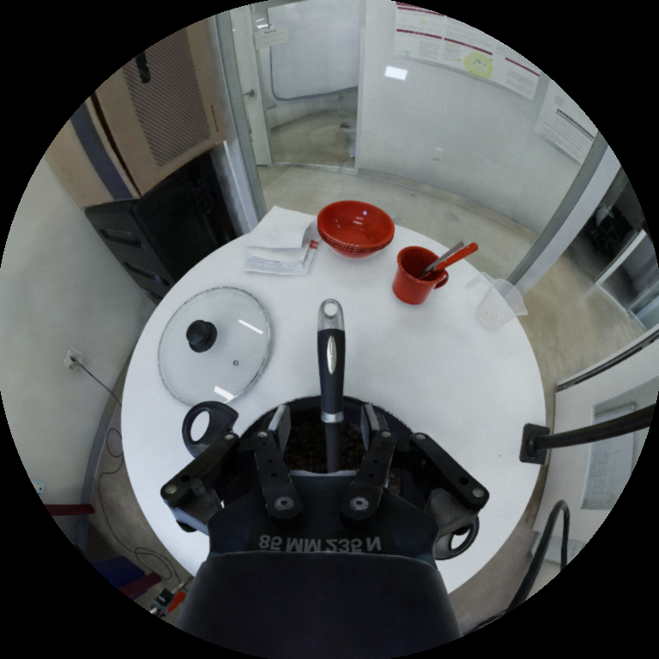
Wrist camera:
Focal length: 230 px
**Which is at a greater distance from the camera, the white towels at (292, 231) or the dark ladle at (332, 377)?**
white towels

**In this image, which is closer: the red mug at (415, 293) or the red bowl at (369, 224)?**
red mug

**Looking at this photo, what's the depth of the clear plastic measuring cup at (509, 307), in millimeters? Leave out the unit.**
382

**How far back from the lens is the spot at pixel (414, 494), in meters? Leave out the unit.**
0.246

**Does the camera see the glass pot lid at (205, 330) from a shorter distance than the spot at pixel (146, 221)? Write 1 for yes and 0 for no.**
1

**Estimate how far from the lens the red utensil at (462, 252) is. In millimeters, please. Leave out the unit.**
326

